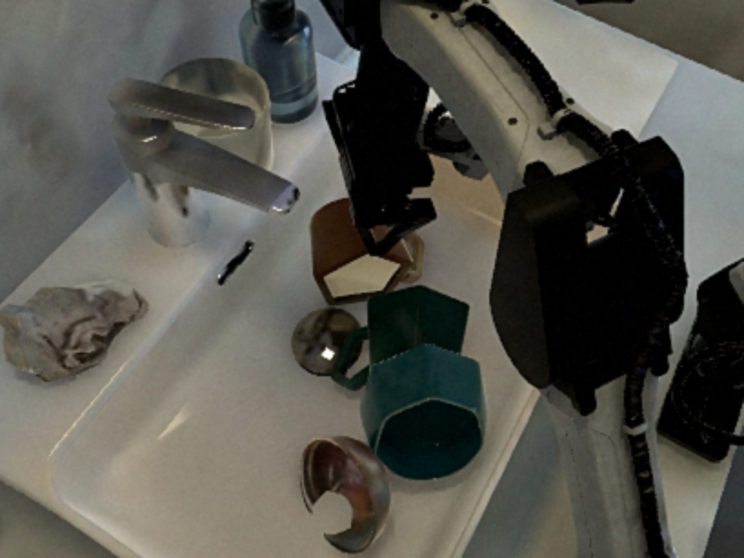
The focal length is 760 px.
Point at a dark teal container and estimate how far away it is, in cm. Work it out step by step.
Location: (437, 426)
Opposite edges: (422, 343), (422, 481)
Size in the image = 481 - 343 = 138 px
Physical size ≈ 11.6 cm
Distance = focal length × physical size / size in the image = 760 × 11.6 / 138 = 63.9 cm
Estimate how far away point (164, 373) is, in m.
0.65
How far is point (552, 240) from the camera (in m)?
0.36
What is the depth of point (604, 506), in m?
0.45
